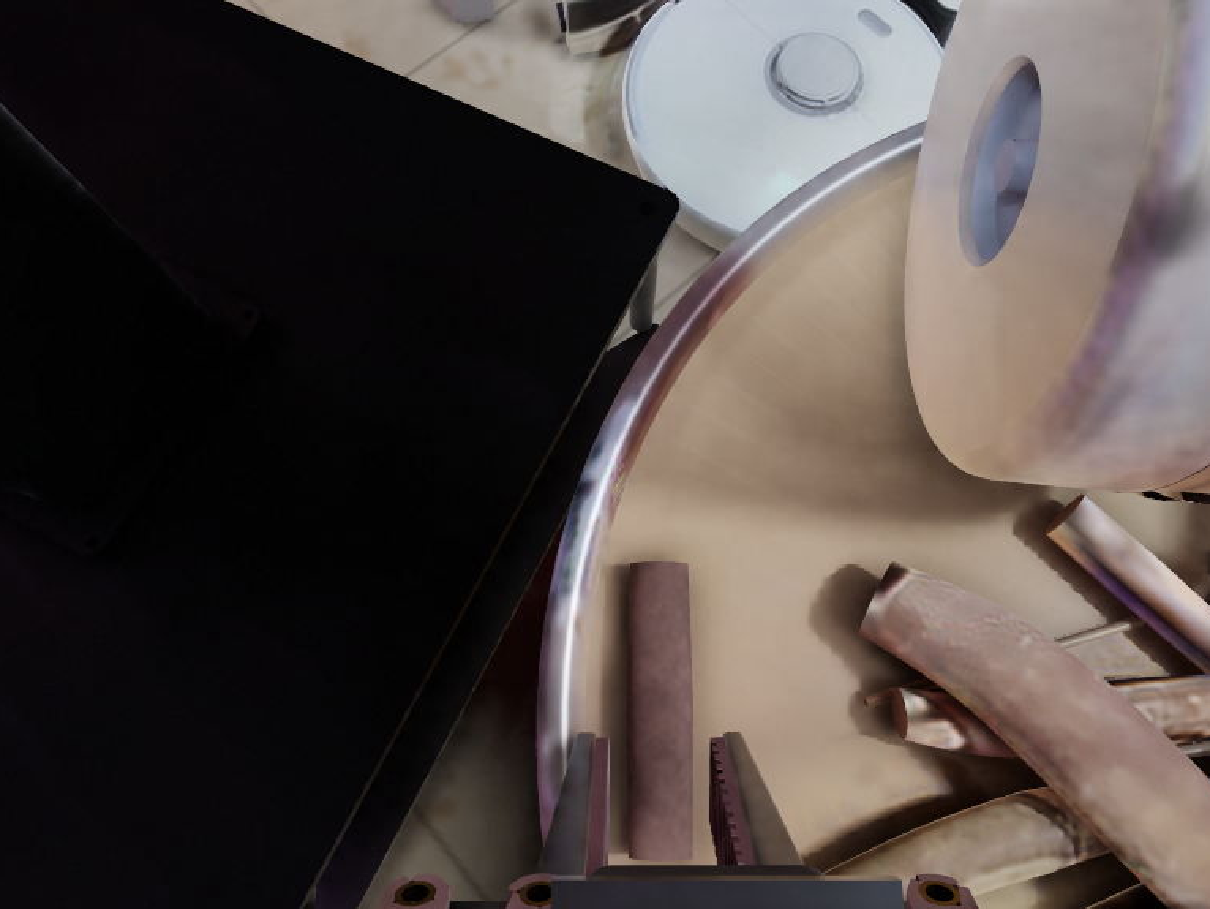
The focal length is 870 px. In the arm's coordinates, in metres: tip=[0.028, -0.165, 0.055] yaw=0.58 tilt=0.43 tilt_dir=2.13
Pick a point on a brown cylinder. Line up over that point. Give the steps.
Brown cylinder: at (667, 792)
Where the gripper would land: (654, 774)
Gap right in the image ≈ 0.003 m
Gap up in the image ≈ -0.004 m
Image right, in the arm's axes = (cos(yaw), sin(yaw)) = (cos(0.58), sin(0.58)) = (0.836, 0.548)
Image up, in the arm's axes = (-sin(yaw), cos(yaw)) = (-0.548, 0.836)
Move = gap right * image right + gap up * image up = 0.003 * (0.836, 0.548) + (-0.004) * (-0.548, 0.836) = (0.005, -0.002) m
Target = tip + move = (0.028, -0.165) + (0.005, -0.002) = (0.033, -0.167) m
Length of the move = sqrt(0.005^2 + (-0.002)^2) = 0.005 m
Already lined up (within 0.02 m)? 0.005 < 0.02, so yes
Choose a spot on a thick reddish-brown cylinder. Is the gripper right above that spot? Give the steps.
Thick reddish-brown cylinder: at (1037, 721)
Where the gripper would land: (654, 774)
Gap right in the image ≈ 0.091 m
Gap up in the image ≈ 0.012 m
Image right, in the arm's axes = (cos(yaw), sin(yaw)) = (cos(0.58), sin(0.58)) = (0.836, 0.548)
Image up, in the arm's axes = (-sin(yaw), cos(yaw)) = (-0.548, 0.836)
Move = gap right * image right + gap up * image up = 0.091 * (0.836, 0.548) + 0.012 * (-0.548, 0.836) = (0.069, 0.060) m
Target = tip + move = (0.028, -0.165) + (0.069, 0.060) = (0.097, -0.105) m
Length of the move = sqrt(0.069^2 + 0.060^2) = 0.091 m
Lined up (within 0.02 m)? 0.091 >= 0.02, so no
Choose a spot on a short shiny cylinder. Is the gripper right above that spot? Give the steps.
Short shiny cylinder: at (1104, 538)
Where the gripper would land: (654, 774)
Gap right in the image ≈ 0.123 m
Gap up in the image ≈ 0.060 m
Image right, in the arm's axes = (cos(yaw), sin(yaw)) = (cos(0.58), sin(0.58)) = (0.836, 0.548)
Image up, in the arm's axes = (-sin(yaw), cos(yaw)) = (-0.548, 0.836)
Move = gap right * image right + gap up * image up = 0.123 * (0.836, 0.548) + 0.060 * (-0.548, 0.836) = (0.070, 0.118) m
Target = tip + move = (0.028, -0.165) + (0.070, 0.118) = (0.098, -0.047) m
Length of the move = sqrt(0.070^2 + 0.118^2) = 0.137 m
Lined up (within 0.02 m)? 0.137 >= 0.02, so no
